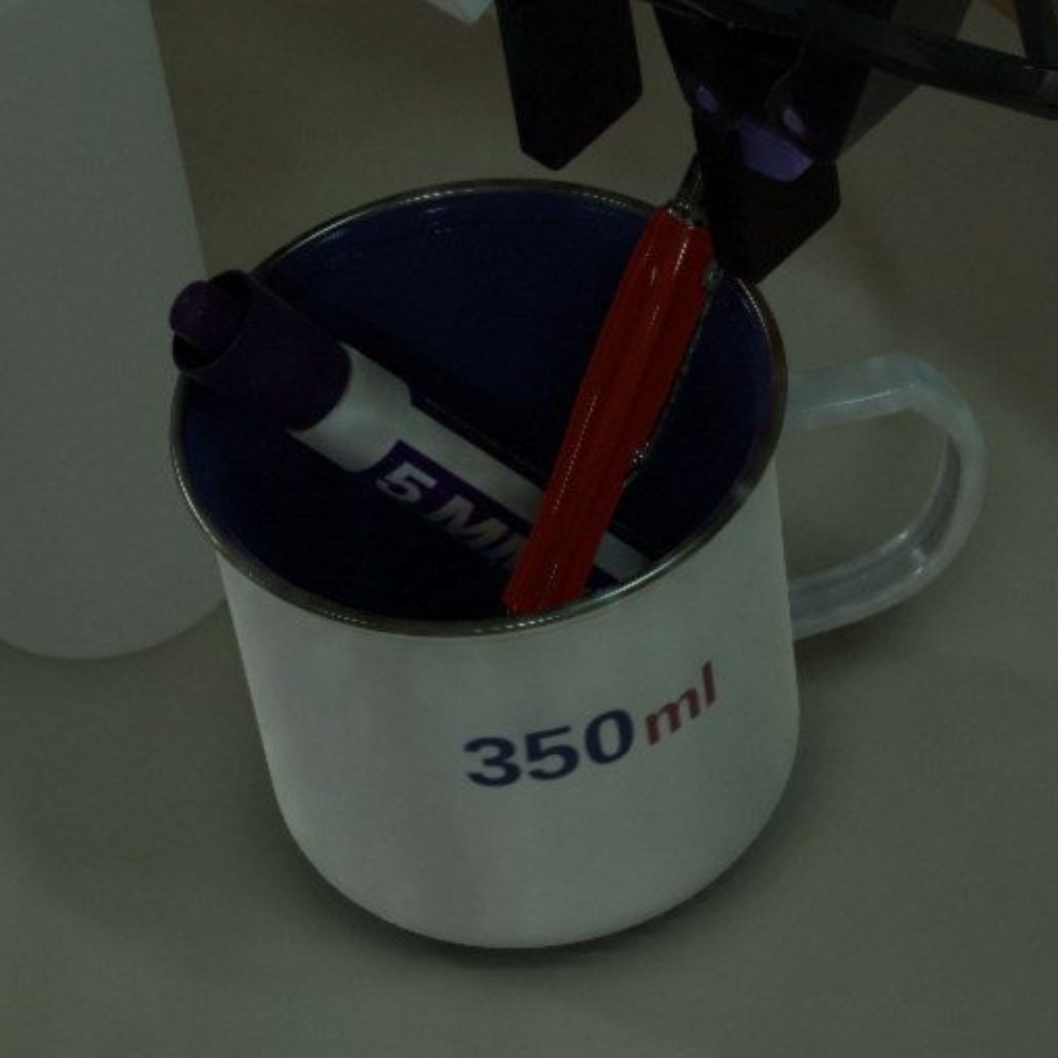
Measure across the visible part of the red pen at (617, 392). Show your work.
True size ≈ 1.5 cm
Endpoints: (583, 380), (673, 414)
Size in the image = √((673 − 583)² + (414 − 380)²) = 96 px
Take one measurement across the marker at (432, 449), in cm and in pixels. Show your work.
True size ≈ 1.7 cm
Endpoints: (398, 503), (455, 415)
Size in the image = √((455 − 398)² + (503 − 415)²) = 105 px
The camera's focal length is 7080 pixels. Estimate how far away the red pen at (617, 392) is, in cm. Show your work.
Distance = focal length × true size / size in the image = 7080 × 1.5 / 96 = 110.6 cm
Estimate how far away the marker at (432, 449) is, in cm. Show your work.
Distance = focal length × true size / size in the image = 7080 × 1.7 / 105 = 114.6 cm
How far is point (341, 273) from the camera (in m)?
1.138
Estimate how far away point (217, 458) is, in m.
1.122
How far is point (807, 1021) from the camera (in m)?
1.125
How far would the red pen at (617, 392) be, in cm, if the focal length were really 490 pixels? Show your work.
Distance = focal length × true size / size in the image = 490 × 1.5 / 96 = 7.7 cm
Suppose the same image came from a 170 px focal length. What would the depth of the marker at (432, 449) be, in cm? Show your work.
Distance = focal length × true size / size in the image = 170 × 1.7 / 105 = 2.8 cm
